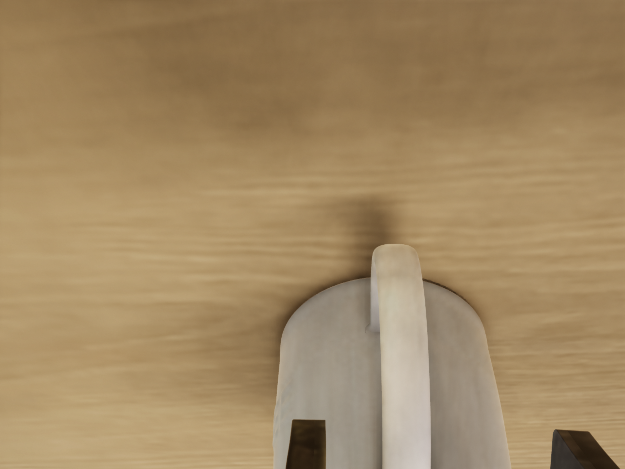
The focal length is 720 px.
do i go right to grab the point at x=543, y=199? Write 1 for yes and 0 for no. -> 1
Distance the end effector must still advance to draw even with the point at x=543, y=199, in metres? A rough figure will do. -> Around 0.11 m.
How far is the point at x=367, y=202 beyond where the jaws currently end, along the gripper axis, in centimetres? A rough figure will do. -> Around 11 cm.
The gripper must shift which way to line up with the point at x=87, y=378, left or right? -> Left.
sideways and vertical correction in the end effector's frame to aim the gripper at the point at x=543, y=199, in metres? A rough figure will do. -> 0.05 m to the right, then 0.05 m up.
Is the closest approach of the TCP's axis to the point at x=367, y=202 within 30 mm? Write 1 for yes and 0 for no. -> 0
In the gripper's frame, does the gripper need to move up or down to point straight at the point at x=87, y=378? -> Down.
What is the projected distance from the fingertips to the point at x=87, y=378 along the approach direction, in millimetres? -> Around 165 mm.
